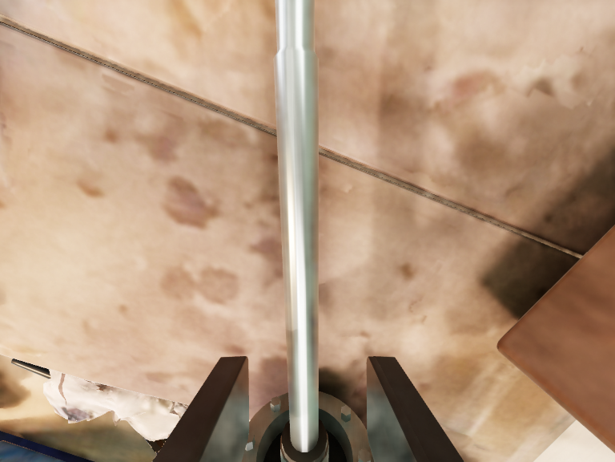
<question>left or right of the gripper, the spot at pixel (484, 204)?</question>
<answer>It's right for the spot at pixel (484, 204).</answer>
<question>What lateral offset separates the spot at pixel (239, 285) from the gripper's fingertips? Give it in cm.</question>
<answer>Probably 2.3 centimeters left.</answer>
